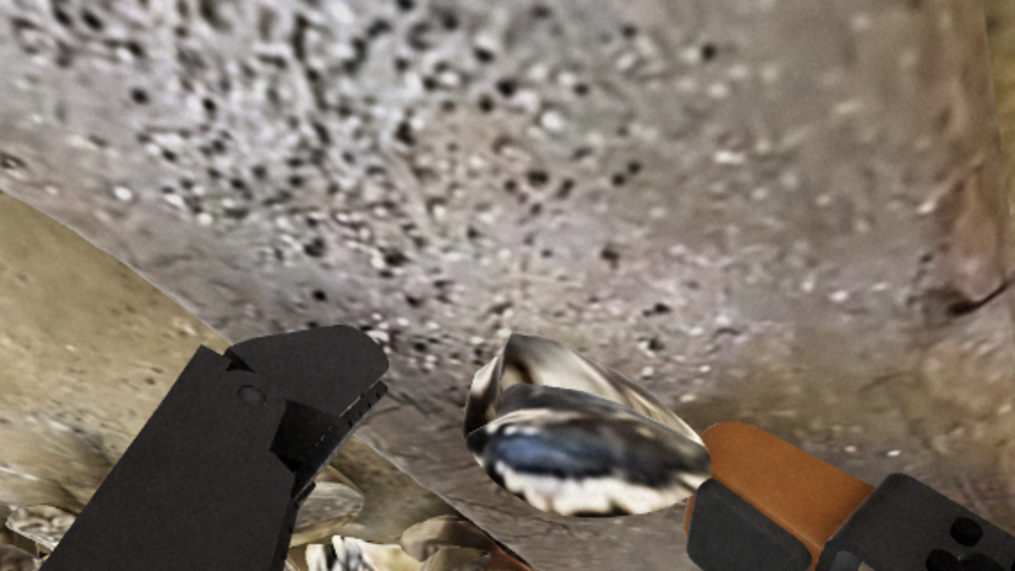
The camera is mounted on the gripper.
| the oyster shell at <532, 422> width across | 1.8 inches. |
